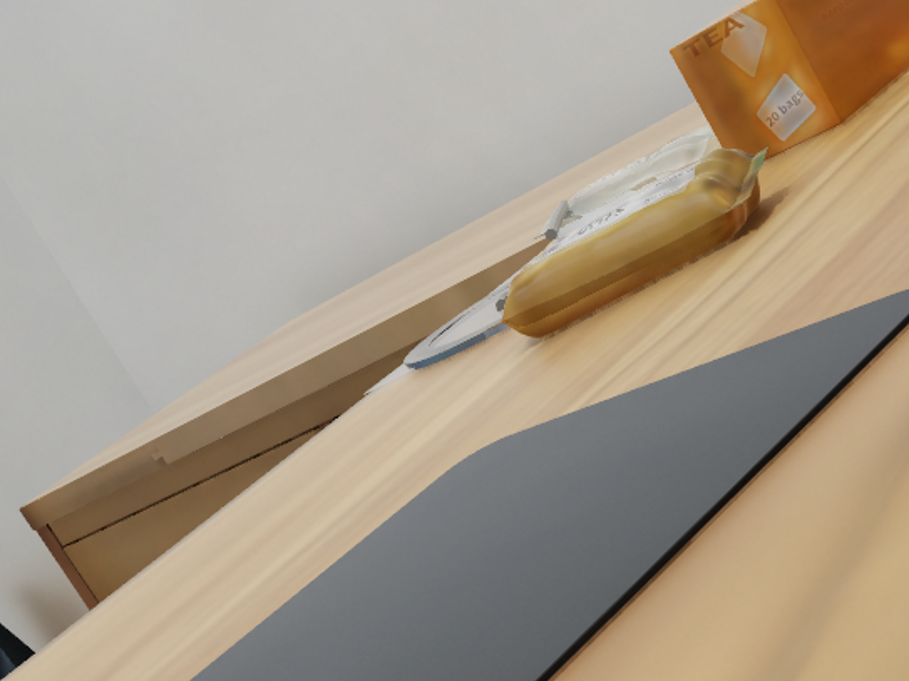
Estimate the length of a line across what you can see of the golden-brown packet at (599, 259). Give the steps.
True size ≈ 12.5 cm
Edges: (504, 310), (758, 175)
Size in pixels = √((758 - 504)² + (310 - 175)²) = 288 px
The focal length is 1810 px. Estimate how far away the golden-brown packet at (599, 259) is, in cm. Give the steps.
Distance = focal length · true size / size in pixels = 1810 · 12.5 / 288 = 78.6 cm
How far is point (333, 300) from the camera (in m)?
1.90
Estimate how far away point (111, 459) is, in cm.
160.5
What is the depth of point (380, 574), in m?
0.54
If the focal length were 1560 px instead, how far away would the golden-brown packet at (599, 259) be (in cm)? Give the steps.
Distance = focal length · true size / size in pixels = 1560 · 12.5 / 288 = 67.7 cm
